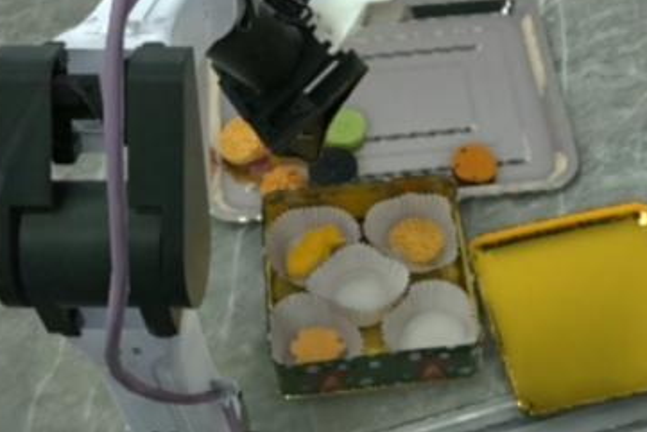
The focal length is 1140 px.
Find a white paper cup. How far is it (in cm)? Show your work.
Pixel: (423, 205)
Edges: (371, 243), (455, 222)
Size in the image = √((455 − 371)² + (243 − 222)²) = 87 px
Physical size ≈ 7.7 cm
Depth = focal length × physical size / size in the image = 1140 × 7.7 / 87 = 100.9 cm
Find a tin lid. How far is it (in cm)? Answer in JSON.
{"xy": [583, 305], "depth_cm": 97.6}
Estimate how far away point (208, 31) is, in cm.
66.4
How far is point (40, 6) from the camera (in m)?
1.189
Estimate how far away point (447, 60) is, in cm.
114.6
